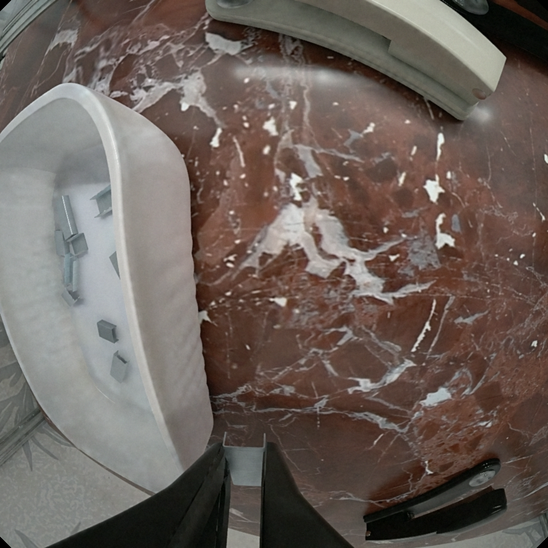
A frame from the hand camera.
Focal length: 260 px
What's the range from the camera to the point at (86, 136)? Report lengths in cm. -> 11 centimeters.
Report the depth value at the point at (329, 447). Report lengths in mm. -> 160 millimeters.
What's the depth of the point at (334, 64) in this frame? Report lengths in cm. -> 9 centimeters.
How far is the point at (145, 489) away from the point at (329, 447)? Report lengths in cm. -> 36 centimeters.
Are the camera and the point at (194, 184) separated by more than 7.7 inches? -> No.
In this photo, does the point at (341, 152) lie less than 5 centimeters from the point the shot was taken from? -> No.
